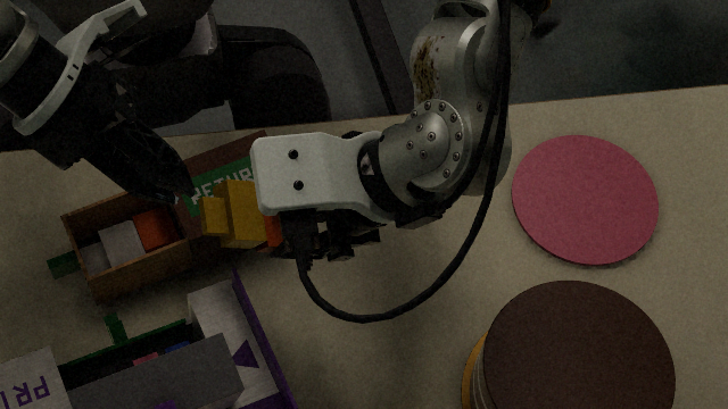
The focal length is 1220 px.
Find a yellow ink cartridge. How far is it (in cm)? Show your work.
Position in the image: (236, 211)
Edges: (226, 179), (236, 247)
Apparent span = √((236 - 226)² + (247 - 179)²) = 69 px
Actual span ≈ 4.7 cm
Distance = focal length · actual span / apparent span = 1220 · 4.7 / 69 = 83.1 cm
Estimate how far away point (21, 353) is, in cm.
91.7
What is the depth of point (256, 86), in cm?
116.1
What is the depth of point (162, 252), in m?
0.92
